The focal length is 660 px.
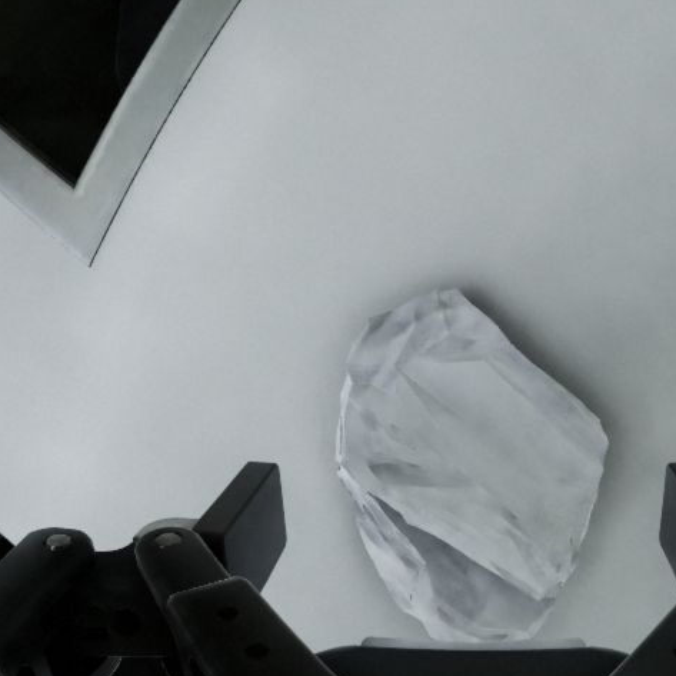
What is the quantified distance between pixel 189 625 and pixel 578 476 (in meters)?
0.12

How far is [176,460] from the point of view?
22.7 cm

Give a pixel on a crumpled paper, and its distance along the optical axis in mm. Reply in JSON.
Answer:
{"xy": [515, 460], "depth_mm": 163}

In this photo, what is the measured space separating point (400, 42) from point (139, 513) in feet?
0.62

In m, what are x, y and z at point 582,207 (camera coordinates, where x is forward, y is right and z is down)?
(0.181, 0.072, -0.038)

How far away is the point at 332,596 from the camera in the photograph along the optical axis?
0.23 metres

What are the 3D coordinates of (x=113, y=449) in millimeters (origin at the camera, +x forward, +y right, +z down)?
(232, -83, 42)

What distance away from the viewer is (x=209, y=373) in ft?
0.71

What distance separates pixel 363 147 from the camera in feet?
0.63

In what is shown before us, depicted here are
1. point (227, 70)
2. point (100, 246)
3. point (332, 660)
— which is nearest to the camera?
point (332, 660)

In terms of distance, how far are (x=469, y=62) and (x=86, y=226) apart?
0.14 metres

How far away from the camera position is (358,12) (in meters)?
0.18

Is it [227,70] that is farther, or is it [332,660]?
[227,70]

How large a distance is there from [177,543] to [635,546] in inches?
6.36

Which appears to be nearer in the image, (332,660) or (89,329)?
(332,660)

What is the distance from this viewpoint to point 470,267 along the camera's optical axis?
19.2cm

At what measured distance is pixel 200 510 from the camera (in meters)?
0.23

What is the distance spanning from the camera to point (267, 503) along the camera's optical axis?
138mm
